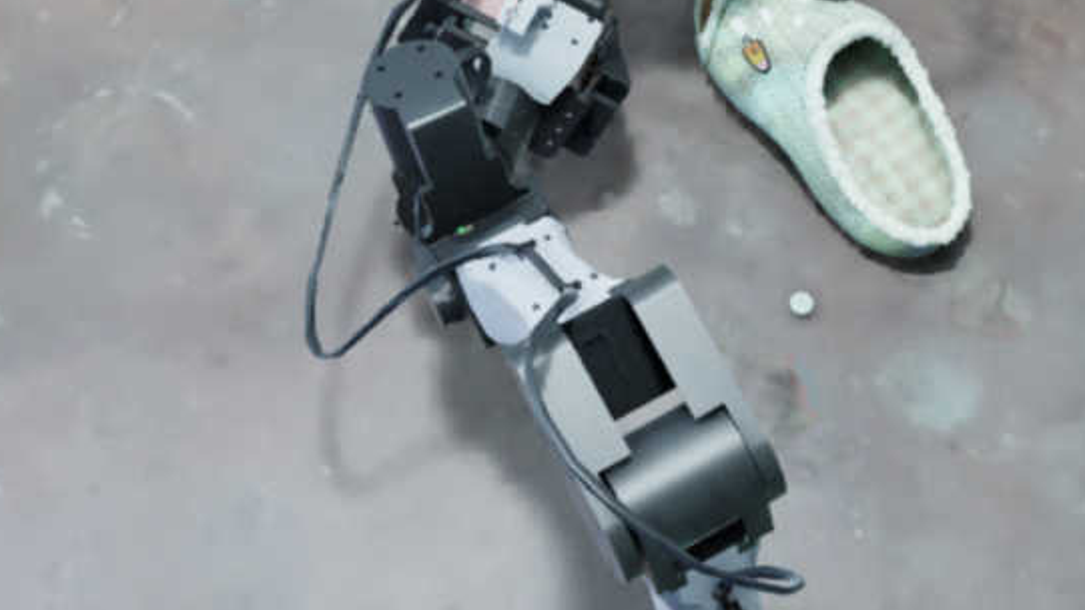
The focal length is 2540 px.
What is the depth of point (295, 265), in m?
1.69
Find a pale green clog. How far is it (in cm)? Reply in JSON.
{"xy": [819, 111], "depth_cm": 163.5}
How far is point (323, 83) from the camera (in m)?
1.75
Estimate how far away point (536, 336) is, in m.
1.18
